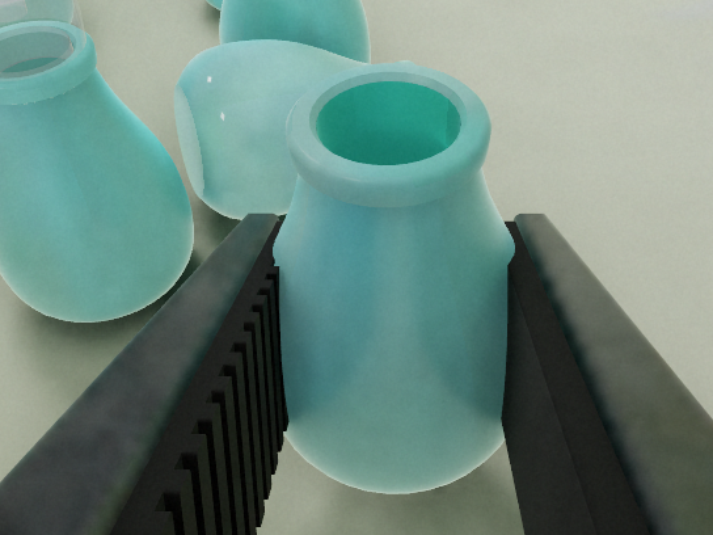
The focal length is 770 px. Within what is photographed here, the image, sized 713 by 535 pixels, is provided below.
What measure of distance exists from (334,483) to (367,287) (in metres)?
0.06

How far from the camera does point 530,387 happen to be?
0.07 meters

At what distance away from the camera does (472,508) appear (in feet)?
0.40

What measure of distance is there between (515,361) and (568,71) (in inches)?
5.91

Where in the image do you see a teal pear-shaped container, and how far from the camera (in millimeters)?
[405, 397], 83 millimeters

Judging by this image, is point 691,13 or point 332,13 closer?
point 332,13

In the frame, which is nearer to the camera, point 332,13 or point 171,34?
point 332,13

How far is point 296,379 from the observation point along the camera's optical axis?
88mm

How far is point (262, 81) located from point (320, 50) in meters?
0.02

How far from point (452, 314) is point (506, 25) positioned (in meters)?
0.17

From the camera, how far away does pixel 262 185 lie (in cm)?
15.0

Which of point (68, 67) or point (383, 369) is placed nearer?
point (383, 369)

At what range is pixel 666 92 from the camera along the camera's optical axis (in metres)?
0.20

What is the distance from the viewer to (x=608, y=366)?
0.06 metres

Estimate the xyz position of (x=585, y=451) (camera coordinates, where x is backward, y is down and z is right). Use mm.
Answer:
(-52, 13, 16)

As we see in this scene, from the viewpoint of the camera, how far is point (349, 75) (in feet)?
0.27

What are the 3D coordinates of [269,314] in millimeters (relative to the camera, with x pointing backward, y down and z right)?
(-82, 5, -9)

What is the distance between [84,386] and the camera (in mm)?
143
